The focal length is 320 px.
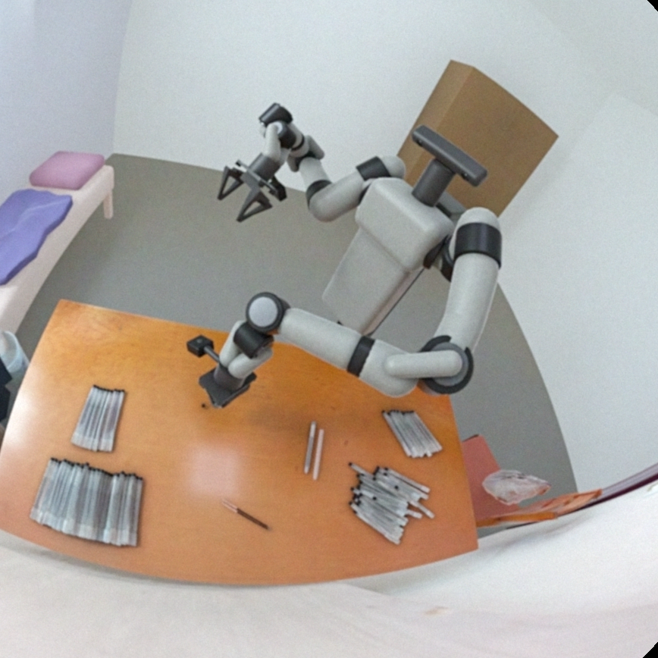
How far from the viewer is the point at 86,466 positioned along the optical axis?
0.452 metres

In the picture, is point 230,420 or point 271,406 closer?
point 230,420

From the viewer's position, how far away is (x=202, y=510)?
0.537 meters

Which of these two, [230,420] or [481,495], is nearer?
[230,420]

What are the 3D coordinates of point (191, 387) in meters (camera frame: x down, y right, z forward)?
(0.137, -0.318, 0.687)

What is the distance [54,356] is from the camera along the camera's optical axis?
0.566 metres

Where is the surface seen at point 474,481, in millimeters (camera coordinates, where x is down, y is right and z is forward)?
(737, 711, 1321)

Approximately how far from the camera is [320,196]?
70.9 cm

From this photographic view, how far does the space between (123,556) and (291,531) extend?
35.3 centimetres

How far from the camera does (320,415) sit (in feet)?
2.556

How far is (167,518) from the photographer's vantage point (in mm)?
497

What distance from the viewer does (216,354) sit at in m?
0.570

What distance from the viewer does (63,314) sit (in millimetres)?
632

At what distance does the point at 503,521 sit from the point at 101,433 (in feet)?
4.382

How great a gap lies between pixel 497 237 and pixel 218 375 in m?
0.540

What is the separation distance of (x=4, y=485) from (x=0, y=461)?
2.17 inches

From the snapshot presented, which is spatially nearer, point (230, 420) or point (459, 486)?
point (230, 420)

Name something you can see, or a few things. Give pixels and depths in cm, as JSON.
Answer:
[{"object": "clear plastic bag", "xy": [516, 484], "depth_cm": 108.9}]
